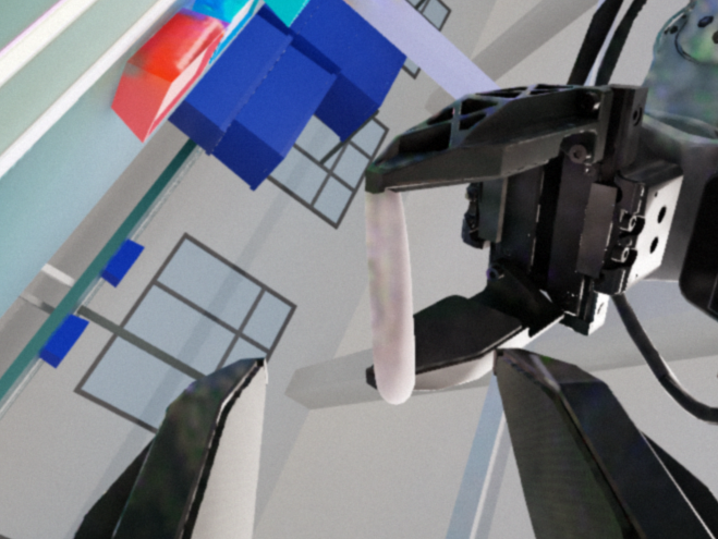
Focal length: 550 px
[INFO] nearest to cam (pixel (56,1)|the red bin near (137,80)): pixel (56,1)
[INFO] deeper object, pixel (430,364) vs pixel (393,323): pixel (430,364)
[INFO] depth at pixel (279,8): 1308 millimetres
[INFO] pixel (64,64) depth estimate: 517 millimetres
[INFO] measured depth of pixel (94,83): 629 millimetres
